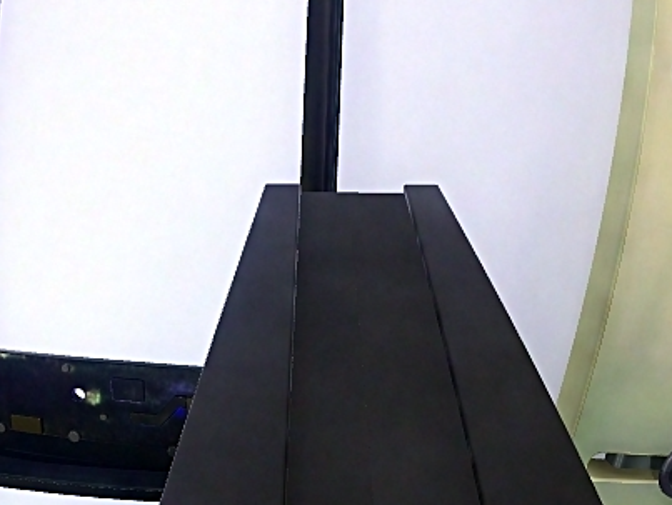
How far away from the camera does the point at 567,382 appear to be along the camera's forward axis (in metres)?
0.12

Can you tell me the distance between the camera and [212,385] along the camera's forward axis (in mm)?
49

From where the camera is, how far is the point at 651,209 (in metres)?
0.11

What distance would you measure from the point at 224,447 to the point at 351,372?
1.3 cm

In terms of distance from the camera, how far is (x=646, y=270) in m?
0.11

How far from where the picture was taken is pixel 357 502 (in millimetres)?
41

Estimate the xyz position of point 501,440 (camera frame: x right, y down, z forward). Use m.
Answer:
(0.013, 0.014, 0.045)

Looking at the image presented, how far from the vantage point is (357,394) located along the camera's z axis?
0.05 metres

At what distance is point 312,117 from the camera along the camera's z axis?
0.379ft

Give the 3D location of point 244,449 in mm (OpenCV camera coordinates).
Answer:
(-7, 15, 44)

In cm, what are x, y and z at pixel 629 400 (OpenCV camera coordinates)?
(6.1, 3.1, 11.6)

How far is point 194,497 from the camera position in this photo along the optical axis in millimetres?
40

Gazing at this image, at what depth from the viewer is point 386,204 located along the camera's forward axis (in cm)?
7.8
